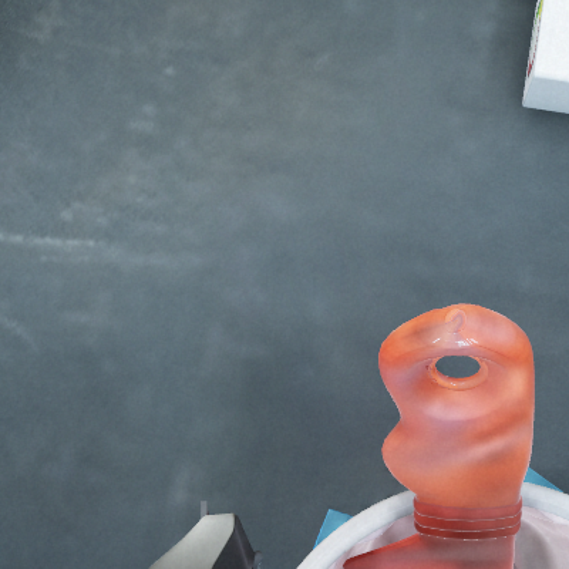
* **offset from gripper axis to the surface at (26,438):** 5.3 inches left; 2.8 inches down
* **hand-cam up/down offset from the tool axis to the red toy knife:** 0.2 inches up
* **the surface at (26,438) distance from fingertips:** 8.1 inches
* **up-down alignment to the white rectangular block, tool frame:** 1.7 inches up
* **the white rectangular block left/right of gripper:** Right
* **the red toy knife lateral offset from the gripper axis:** 0.3 inches right
